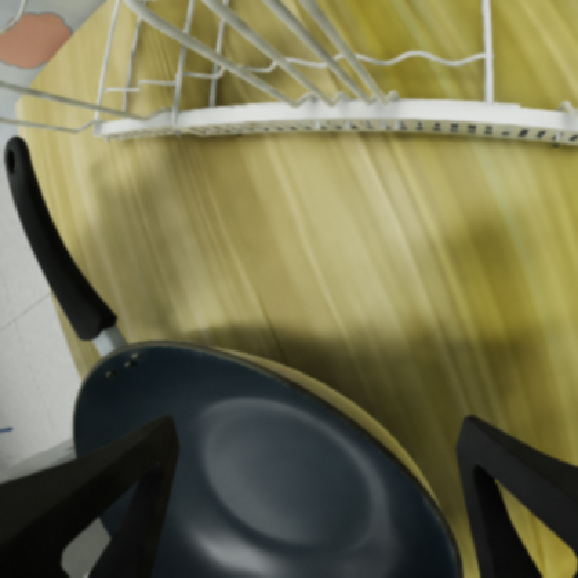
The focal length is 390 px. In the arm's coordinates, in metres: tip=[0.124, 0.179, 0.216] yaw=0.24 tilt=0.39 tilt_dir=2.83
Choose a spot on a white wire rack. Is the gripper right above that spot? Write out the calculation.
White wire rack: pixel (283, 112)
Going straight down, the gripper lands at: (396, 316)
Error right in the image ~ -0.064 m
Error up in the image ~ 0.122 m
Image right, in the arm's axes = (cos(yaw), sin(yaw)) = (cos(0.24), sin(0.24)) = (0.971, 0.238)
Image up, in the arm's axes = (-sin(yaw), cos(yaw)) = (-0.238, 0.971)
Move = error right * image right + error up * image up = -0.064 * (0.971, 0.238) + 0.122 * (-0.238, 0.971) = (-0.091, 0.103) m
New position = tip + move = (0.124, 0.179) + (-0.091, 0.103) = (0.033, 0.282) m
Distance to move = sqrt((-0.091)**2 + 0.103**2) = 0.137 m
Lined up (within 0.02 m)? 0.137 >= 0.02, so no
